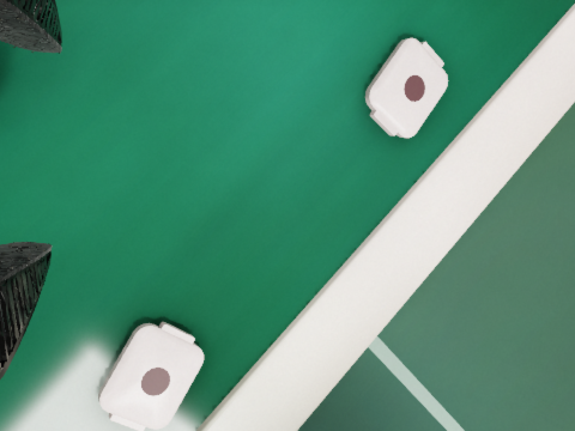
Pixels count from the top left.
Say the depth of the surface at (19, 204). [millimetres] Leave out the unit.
255

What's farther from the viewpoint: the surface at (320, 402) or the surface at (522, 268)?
surface at (522, 268)

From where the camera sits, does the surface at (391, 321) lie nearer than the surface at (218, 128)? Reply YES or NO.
NO

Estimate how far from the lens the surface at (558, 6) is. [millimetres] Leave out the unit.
375

